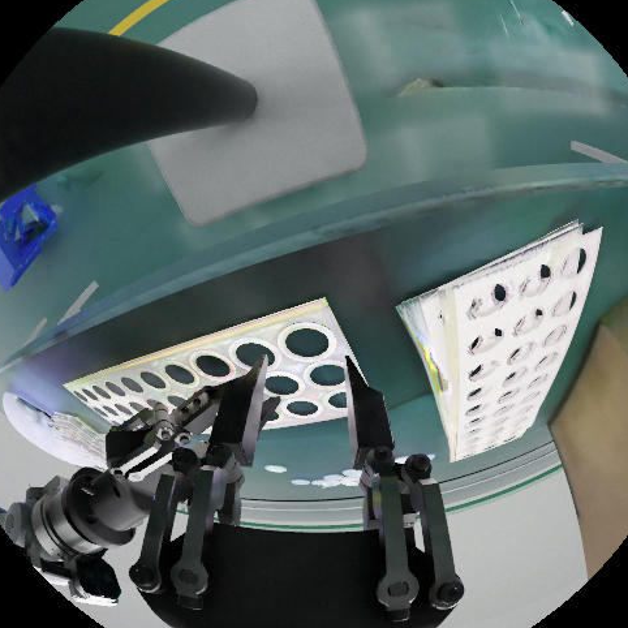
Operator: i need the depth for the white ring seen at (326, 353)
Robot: 15.6 cm
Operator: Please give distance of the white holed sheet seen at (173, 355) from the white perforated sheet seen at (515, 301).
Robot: 21.8 cm
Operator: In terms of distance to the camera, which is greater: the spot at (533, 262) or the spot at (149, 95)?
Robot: The spot at (149, 95)
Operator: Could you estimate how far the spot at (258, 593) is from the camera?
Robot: 4.0 cm
